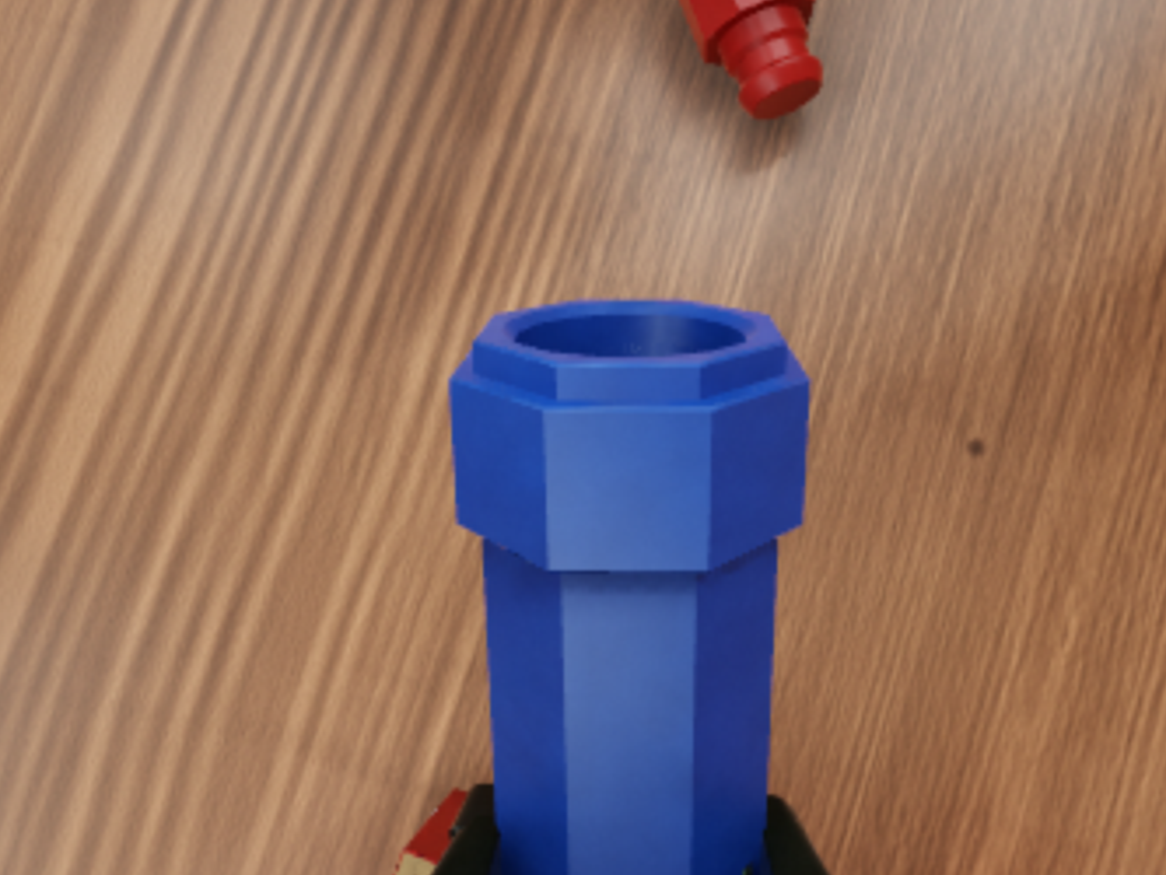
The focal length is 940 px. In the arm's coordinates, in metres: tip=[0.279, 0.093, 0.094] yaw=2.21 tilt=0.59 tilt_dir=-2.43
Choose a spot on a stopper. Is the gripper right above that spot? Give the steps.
Stopper: at (761, 15)
Spot straight below the gripper: (636, 811)
Offset right in the picture ≈ 0.024 m
Offset up in the picture ≈ 0.146 m
Picture right, in the arm's axes = (cos(yaw), sin(yaw)) = (cos(2.21), sin(2.21)) = (-0.597, 0.803)
Picture up, in the arm's axes = (-sin(yaw), cos(yaw)) = (-0.803, -0.597)
Move = offset right * picture right + offset up * picture up = 0.024 * (-0.597, 0.803) + 0.146 * (-0.803, -0.597) = (-0.132, -0.068) m
Target = tip + move = (0.279, 0.093) + (-0.132, -0.068) = (0.147, 0.025) m
Length of the move = sqrt((-0.132)^2 + (-0.068)^2) = 0.148 m
Lined up (within 0.02 m)? 0.148 >= 0.02, so no
